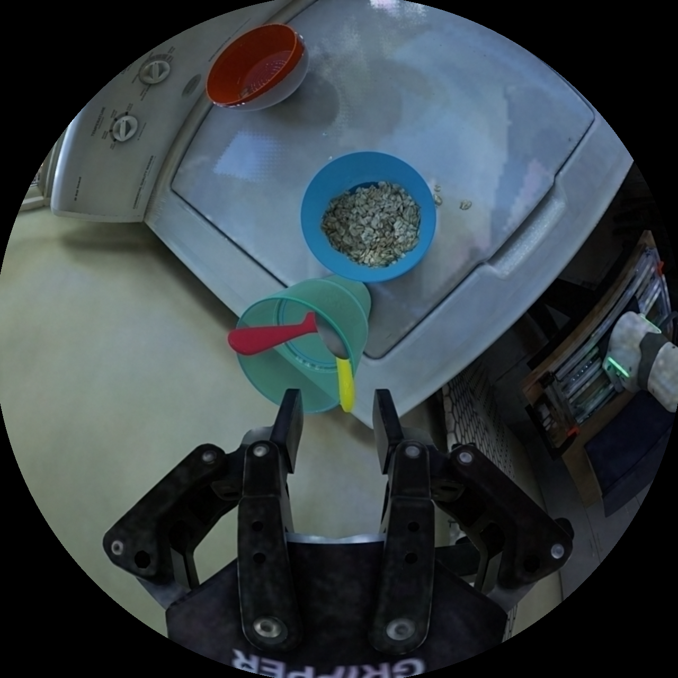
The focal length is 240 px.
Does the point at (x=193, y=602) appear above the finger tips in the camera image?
No
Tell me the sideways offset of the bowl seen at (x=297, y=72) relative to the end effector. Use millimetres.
left: 39
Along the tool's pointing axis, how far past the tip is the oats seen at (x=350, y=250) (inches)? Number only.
5.9
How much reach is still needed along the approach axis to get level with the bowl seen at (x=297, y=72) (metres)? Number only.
0.116
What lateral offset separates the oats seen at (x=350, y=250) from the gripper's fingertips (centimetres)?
right: 1.3
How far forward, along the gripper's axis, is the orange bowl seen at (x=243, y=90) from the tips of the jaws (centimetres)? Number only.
16.7
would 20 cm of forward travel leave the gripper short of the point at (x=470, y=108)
No
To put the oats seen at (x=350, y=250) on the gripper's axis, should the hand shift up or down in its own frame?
up
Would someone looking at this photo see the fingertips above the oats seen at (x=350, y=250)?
No
